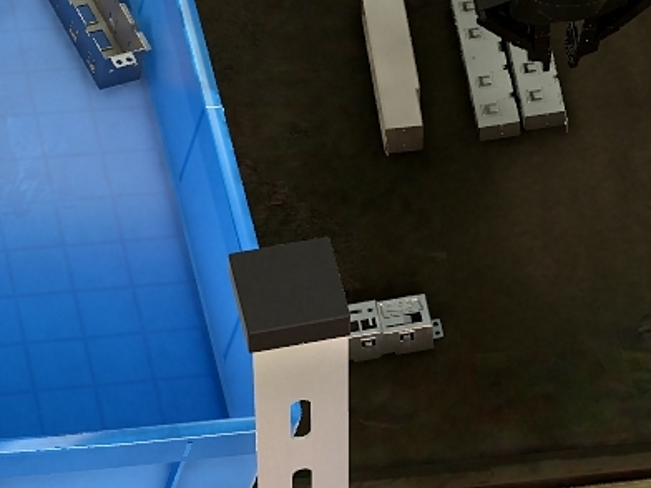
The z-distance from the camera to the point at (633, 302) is 208 centimeters.
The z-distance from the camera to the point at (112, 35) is 189 centimeters.
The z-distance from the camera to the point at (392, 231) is 213 centimeters.
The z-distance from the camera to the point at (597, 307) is 208 centimeters.
